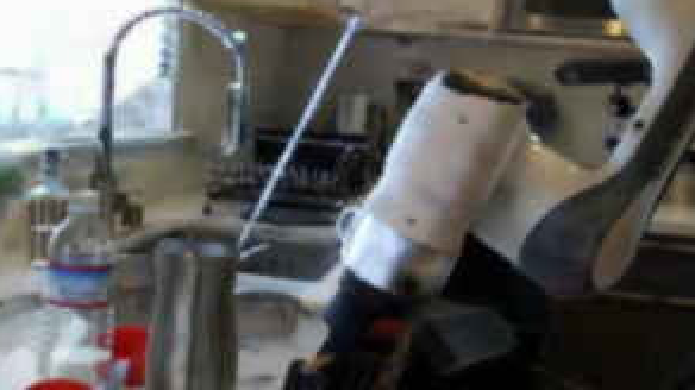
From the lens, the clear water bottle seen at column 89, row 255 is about 0.94 m away.
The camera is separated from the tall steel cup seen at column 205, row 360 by 0.91 m.
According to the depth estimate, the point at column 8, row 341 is 1.16 m from the camera.
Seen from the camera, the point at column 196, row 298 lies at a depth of 0.91 m.
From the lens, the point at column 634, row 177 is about 0.79 m away.
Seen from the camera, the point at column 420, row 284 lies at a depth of 0.80 m.
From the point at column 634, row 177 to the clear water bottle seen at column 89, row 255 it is 0.48 m.
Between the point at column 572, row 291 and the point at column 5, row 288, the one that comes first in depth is the point at column 572, row 291.
